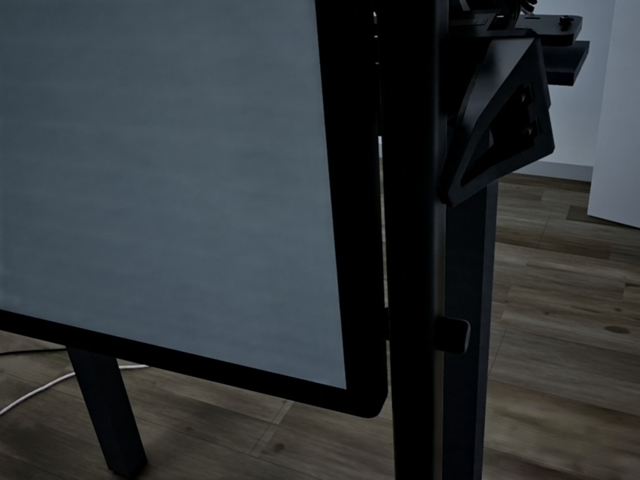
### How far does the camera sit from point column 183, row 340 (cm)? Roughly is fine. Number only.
43

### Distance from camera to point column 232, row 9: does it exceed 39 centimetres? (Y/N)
N

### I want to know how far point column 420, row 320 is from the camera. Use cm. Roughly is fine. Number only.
34

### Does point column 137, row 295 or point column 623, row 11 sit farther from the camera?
point column 623, row 11

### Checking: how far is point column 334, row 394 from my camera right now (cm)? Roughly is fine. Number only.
40

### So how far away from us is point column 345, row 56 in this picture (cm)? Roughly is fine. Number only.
29

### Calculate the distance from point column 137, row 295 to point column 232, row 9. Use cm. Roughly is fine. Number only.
20

